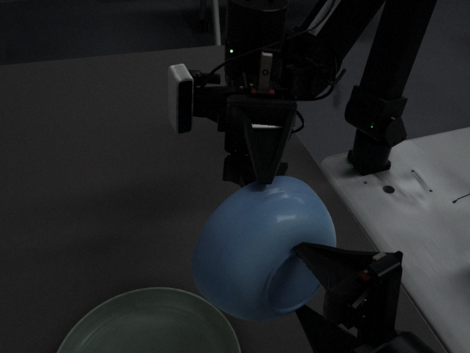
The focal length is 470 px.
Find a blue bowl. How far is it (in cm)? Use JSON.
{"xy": [246, 282], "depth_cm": 35.9}
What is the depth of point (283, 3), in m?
0.462
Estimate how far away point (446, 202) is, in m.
0.745
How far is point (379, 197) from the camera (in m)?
0.749
